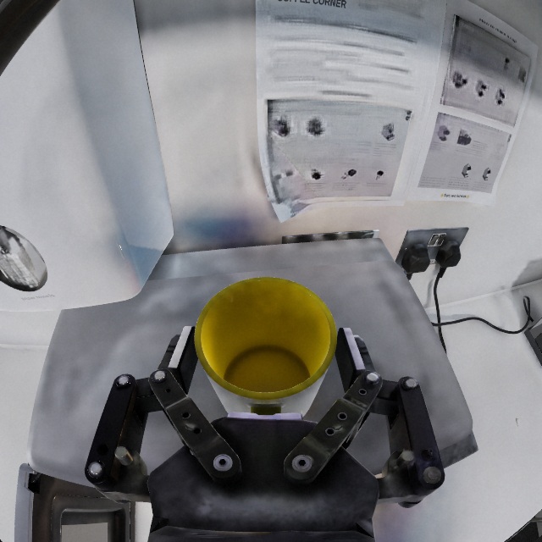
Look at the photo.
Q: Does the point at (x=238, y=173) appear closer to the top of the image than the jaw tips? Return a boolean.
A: true
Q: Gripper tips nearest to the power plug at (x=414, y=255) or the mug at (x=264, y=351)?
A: mug
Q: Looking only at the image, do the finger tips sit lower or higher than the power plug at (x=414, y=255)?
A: lower
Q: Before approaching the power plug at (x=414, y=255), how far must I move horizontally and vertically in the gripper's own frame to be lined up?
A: 23.6 centimeters right, 4.7 centimeters down
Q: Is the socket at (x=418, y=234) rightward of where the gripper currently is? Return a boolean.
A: true
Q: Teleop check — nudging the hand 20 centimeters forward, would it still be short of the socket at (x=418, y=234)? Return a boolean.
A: true
